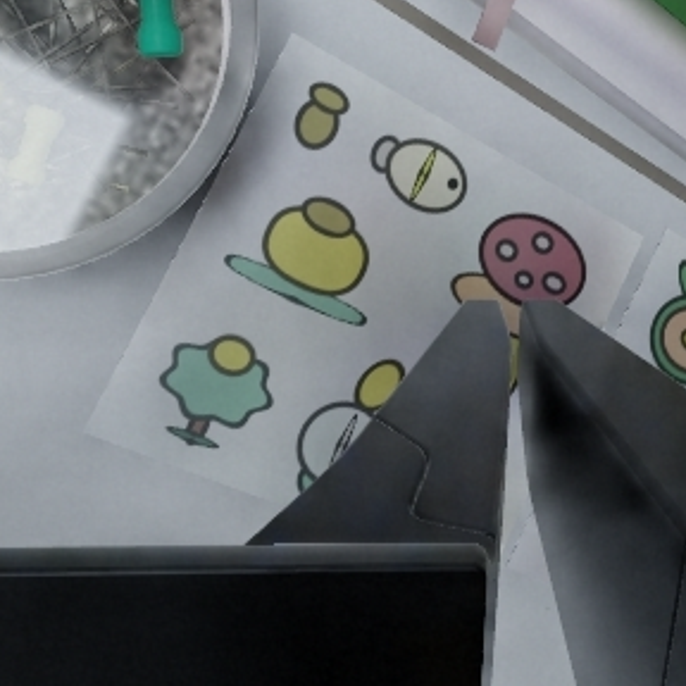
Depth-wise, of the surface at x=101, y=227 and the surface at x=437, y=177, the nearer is the surface at x=101, y=227.
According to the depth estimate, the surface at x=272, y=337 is 15.4 centimetres from the camera.
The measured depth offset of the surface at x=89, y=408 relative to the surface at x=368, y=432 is 7.6 centimetres.
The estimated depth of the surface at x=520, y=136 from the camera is 16.2 centimetres.
